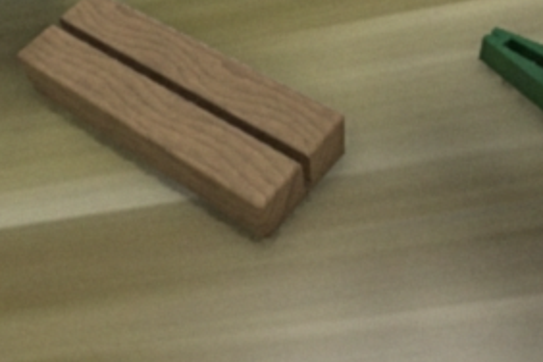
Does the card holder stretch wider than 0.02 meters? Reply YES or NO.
YES.

